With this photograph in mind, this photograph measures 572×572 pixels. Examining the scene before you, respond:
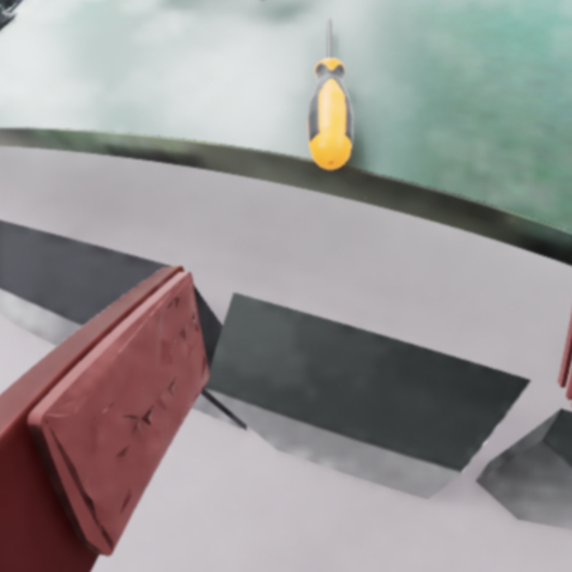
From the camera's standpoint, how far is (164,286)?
0.073 meters

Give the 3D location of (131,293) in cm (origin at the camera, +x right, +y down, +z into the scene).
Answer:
(-2.4, 0.1, 6.9)

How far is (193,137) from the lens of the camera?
0.274 meters

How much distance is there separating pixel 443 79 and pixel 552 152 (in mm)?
86

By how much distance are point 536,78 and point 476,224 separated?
0.131 m

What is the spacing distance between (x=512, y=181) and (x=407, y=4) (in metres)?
0.209

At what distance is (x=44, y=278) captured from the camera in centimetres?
70.1

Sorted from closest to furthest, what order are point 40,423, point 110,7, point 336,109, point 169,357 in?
point 40,423 < point 169,357 < point 336,109 < point 110,7

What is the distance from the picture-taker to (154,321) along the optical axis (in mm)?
65

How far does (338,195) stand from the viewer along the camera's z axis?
259mm

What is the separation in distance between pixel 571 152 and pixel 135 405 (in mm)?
258

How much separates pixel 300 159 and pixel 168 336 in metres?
0.194

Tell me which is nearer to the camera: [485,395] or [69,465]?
[69,465]

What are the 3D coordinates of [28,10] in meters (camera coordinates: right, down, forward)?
(-0.382, -0.404, 0.533)

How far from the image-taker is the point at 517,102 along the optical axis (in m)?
0.248

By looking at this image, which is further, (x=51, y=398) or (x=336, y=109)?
(x=336, y=109)

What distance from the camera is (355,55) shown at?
0.961 feet

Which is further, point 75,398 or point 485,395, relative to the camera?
point 485,395

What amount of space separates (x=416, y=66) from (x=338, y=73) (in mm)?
59

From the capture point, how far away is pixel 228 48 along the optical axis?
0.326 m

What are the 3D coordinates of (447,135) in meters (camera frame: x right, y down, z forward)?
(0.085, -0.085, 0.239)

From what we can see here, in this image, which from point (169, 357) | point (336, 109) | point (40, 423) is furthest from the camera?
point (336, 109)

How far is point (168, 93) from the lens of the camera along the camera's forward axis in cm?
30.8
